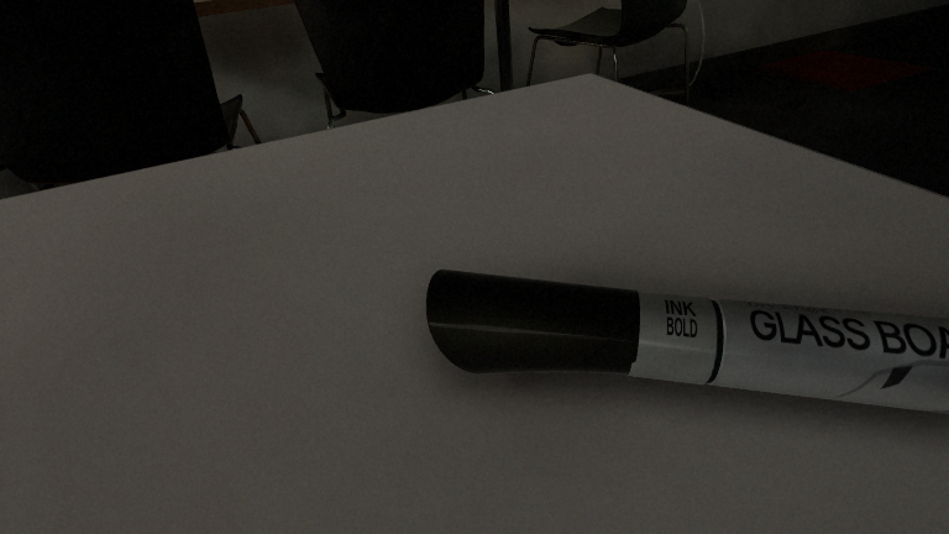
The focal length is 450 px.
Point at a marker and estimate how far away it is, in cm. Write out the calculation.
Pixel: (788, 355)
Opposite edges: (787, 394), (797, 305)
Span in pixels = √((797 − 787)² + (394 − 305)²) = 90 px
Real span ≈ 1.5 cm
Depth = focal length × real span ÷ span in pixels = 450 × 1.5 ÷ 90 = 7.5 cm
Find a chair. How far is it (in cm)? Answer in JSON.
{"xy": [620, 31], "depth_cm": 147.5}
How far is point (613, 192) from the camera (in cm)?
15.6
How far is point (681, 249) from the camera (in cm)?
12.7
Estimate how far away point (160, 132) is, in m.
0.962
